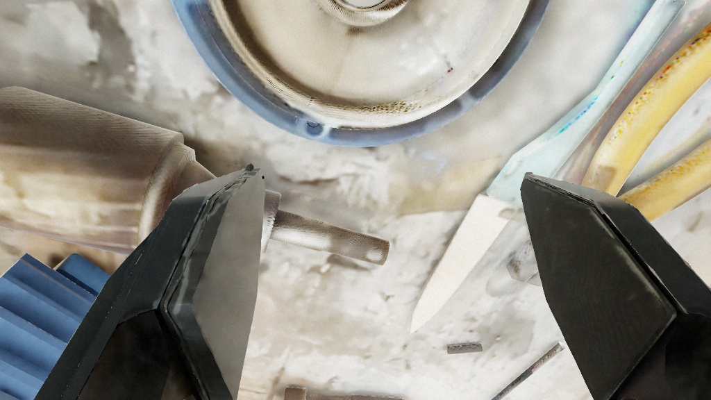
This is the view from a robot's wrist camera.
distance camera to the yellow handled pliers at pixel column 639, row 127 ... 15 cm
camera-to-small dark pin at pixel column 471, row 347 distance ... 22 cm
lens-to-thin metal rod at pixel column 555, row 351 distance ... 23 cm
line length the thin metal rod at pixel column 555, row 351 to the knife at pixel column 446, row 274 ... 9 cm
z offset the knife at pixel column 446, row 274 from pixel column 564, row 256 ... 11 cm
